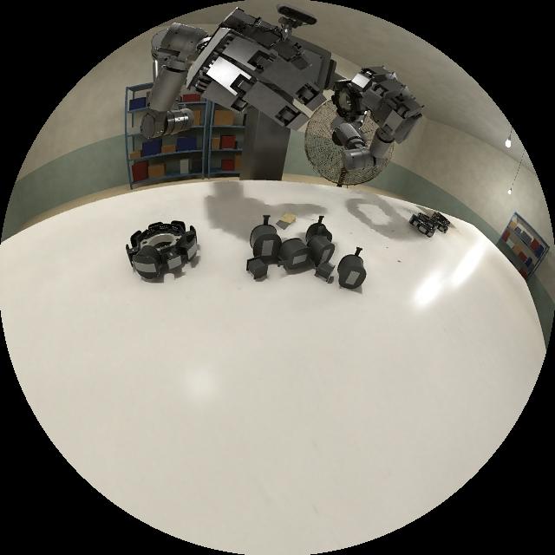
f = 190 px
Hey, which is nearer the camera, the small dark flanged block near (259, 269) or pixel (215, 317)?
pixel (215, 317)
Given 30 centimeters, is the dark grey rounded drum near (268, 248) nearer the camera than that?
yep
Tell me how far into the scene pixel (114, 385) sits, measured from the camera. Use cm.
9.0
Is pixel (355, 470) out past 4 centimeters from the camera?
yep
How far from the camera would you say pixel (147, 337) is? Use cm.
12.7
So how far away from us is pixel (234, 299) in this picture? Use cm.
17.2
